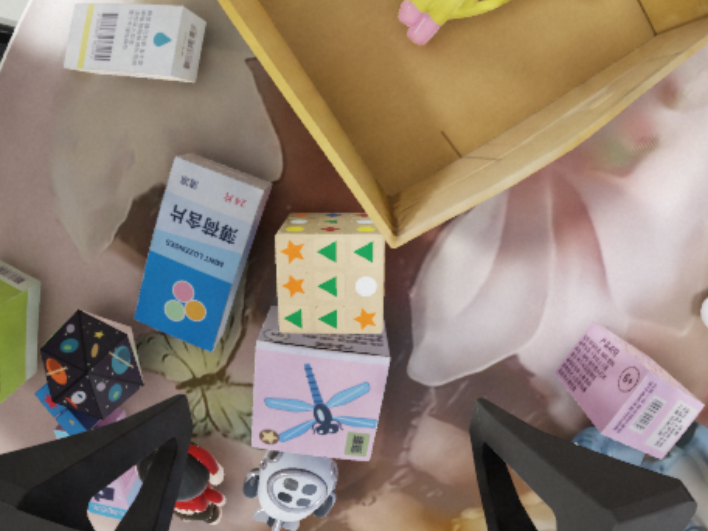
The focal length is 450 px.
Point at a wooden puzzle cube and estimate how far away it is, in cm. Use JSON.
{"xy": [323, 263], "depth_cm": 20.2}
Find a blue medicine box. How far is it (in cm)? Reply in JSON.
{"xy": [194, 286], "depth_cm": 23.1}
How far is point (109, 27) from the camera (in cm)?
19.2
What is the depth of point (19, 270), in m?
0.254
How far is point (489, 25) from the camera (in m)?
0.227
